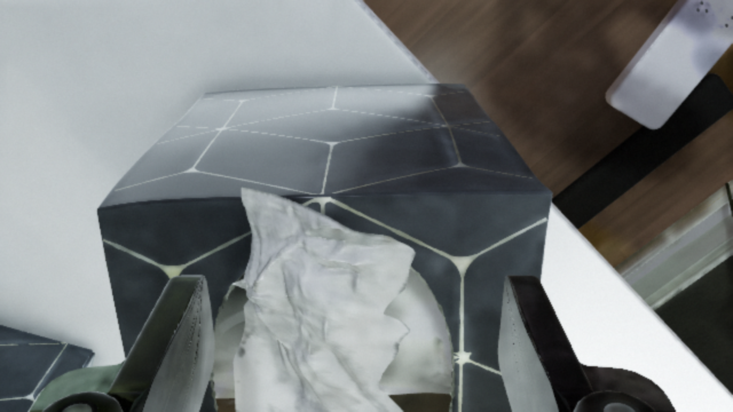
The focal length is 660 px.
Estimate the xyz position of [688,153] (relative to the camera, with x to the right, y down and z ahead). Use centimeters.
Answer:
(53.2, -8.6, 108.9)

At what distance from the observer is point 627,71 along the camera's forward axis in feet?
3.327

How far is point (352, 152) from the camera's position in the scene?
193 mm

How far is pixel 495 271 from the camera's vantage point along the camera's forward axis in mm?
171

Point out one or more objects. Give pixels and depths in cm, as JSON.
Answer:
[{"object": "tissue", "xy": [317, 299], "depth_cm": 14.2}]

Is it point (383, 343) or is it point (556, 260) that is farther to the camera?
point (556, 260)

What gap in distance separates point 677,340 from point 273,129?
24.5cm

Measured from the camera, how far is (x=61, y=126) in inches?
11.33

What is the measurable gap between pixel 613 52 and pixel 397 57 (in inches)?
33.32

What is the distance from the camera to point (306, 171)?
0.587 feet

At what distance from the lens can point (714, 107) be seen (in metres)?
1.027

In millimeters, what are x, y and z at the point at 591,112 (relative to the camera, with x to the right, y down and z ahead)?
(361, -150, 1058)

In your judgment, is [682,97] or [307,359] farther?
[682,97]

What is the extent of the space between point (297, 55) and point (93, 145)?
0.100m

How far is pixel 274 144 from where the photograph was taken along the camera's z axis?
0.660ft

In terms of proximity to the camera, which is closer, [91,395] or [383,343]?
[91,395]

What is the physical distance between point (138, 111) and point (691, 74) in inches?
37.21

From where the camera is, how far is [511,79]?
40.72 inches
